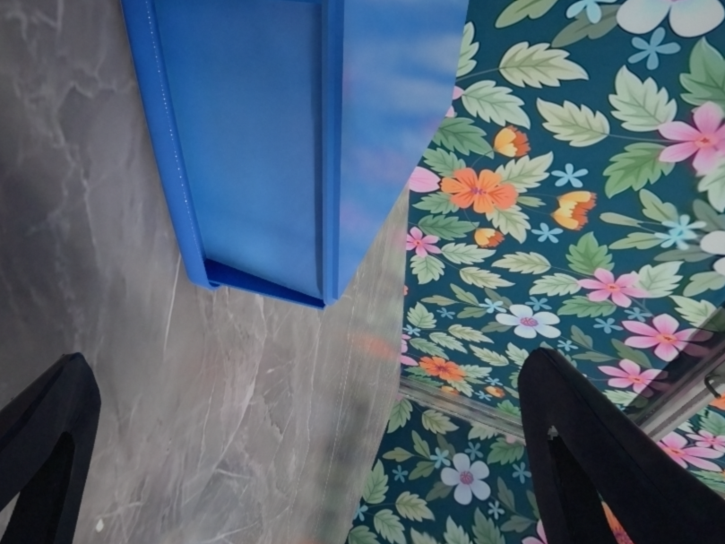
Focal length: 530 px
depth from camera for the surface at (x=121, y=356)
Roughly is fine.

It's roughly 7 inches from the lens.

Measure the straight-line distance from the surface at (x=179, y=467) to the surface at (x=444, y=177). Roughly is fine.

Just about 18 inches.

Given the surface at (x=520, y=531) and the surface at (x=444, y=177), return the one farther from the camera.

The surface at (x=520, y=531) is further.

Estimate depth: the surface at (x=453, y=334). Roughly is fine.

36 inches from the camera.

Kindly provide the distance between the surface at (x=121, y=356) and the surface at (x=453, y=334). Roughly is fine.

Estimated: 30 inches.

